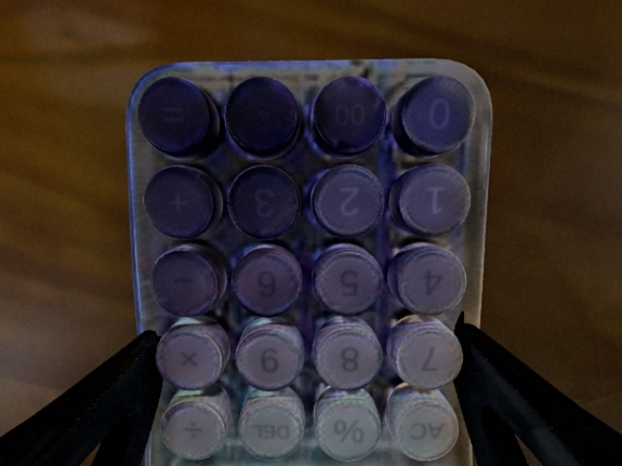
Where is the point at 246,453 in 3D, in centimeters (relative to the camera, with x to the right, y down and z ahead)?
(-1.9, 6.6, 10.5)

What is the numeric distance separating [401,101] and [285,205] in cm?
3.7

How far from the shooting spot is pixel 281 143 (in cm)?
7.9

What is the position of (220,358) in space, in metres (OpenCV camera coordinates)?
(-0.023, 0.032, 0.088)

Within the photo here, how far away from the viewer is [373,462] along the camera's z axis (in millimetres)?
104

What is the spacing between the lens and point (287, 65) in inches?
3.41

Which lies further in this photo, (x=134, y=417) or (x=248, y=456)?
(x=248, y=456)

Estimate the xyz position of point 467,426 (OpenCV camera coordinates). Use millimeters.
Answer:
(39, 49, 88)

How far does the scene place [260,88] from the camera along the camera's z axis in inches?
3.05

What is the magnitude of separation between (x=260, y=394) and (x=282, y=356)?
0.015 meters

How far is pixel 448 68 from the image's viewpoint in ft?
0.280

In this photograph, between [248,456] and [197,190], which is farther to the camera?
[248,456]

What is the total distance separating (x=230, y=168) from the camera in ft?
0.302

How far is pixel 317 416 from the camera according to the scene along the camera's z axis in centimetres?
9.2

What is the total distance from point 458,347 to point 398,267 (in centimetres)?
2.5

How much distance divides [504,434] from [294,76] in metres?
0.100

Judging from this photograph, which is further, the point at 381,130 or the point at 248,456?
the point at 248,456

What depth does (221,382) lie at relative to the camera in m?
0.103

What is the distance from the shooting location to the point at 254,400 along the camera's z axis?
92mm

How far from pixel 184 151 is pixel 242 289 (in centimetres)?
3.5
